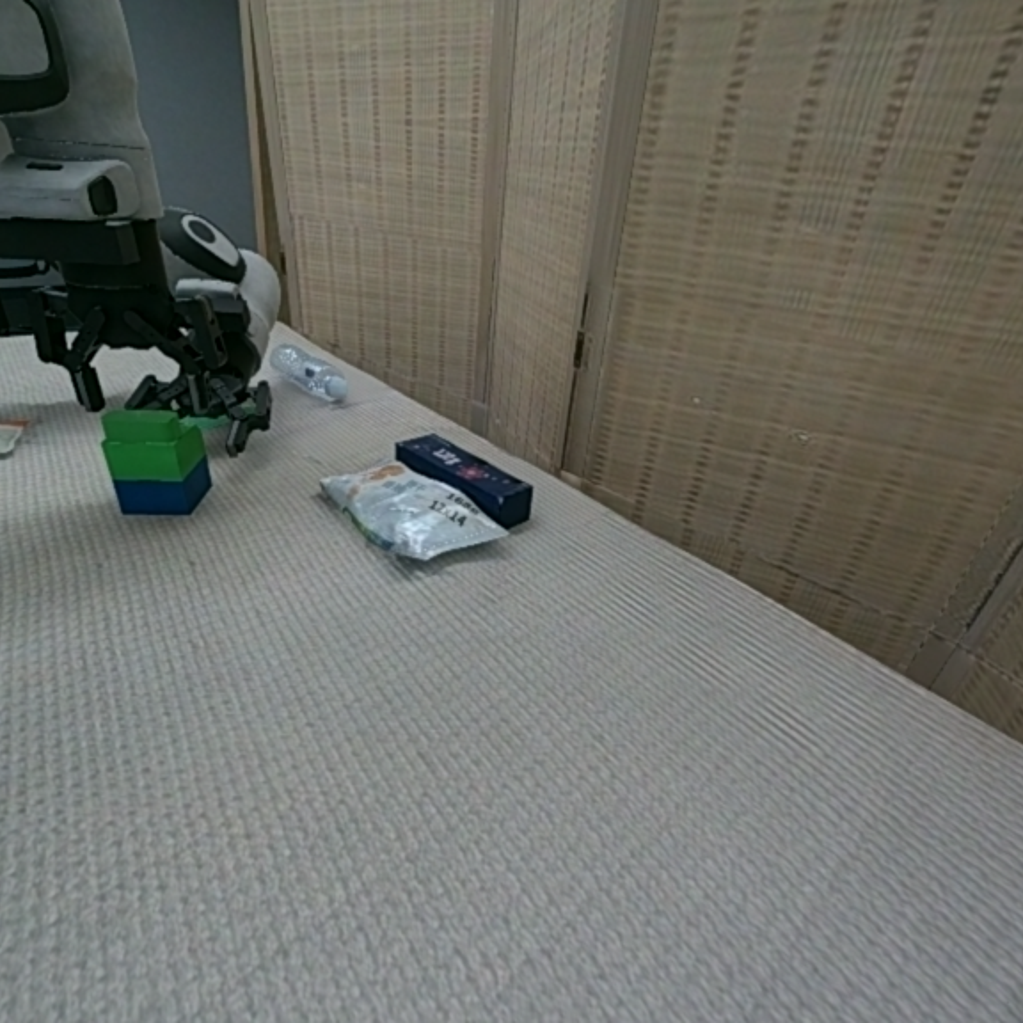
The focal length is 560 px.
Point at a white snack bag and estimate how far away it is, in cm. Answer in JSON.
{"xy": [437, 515], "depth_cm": 51.8}
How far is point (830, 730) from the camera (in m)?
0.367
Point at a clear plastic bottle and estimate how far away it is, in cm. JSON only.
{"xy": [317, 375], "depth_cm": 80.6}
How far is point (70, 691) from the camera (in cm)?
35.6
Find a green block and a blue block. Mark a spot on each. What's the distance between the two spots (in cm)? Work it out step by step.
Green block: at (167, 452), depth ~ 50.8 cm
Blue block: at (148, 501), depth ~ 53.2 cm
Difference in the image plane ~ 5.5 cm
Depth difference = 53.2 - 50.8 = 2.4 cm
Total distance = sqrt(difference in the image plane**2 + depth difference**2) = sqrt(5.5**2 + 2.4**2) = 6.0 cm
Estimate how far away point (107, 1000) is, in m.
0.227
